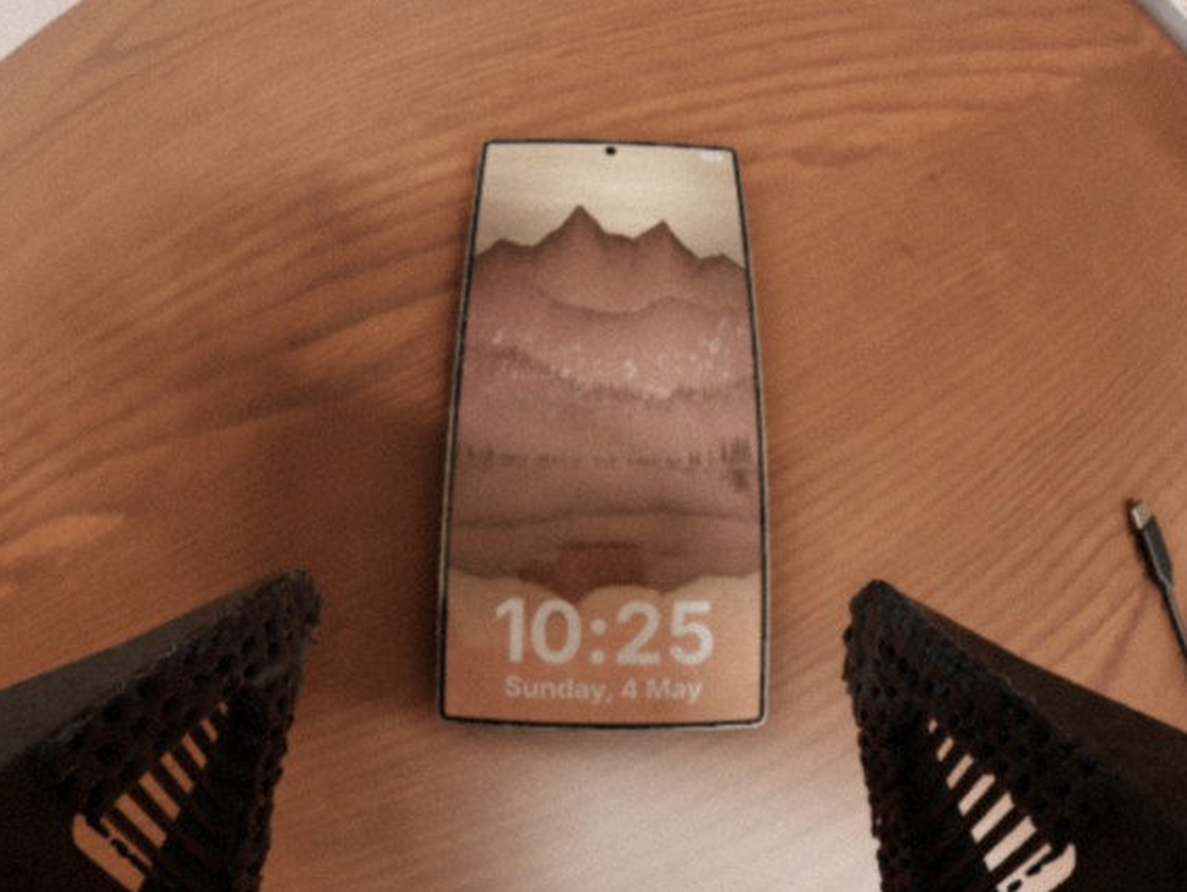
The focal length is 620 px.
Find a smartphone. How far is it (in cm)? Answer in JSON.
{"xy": [579, 586], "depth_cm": 14.0}
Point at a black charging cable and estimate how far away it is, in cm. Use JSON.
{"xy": [1181, 628], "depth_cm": 13.5}
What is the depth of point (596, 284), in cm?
16.1
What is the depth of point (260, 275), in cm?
17.5
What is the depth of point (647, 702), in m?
0.132
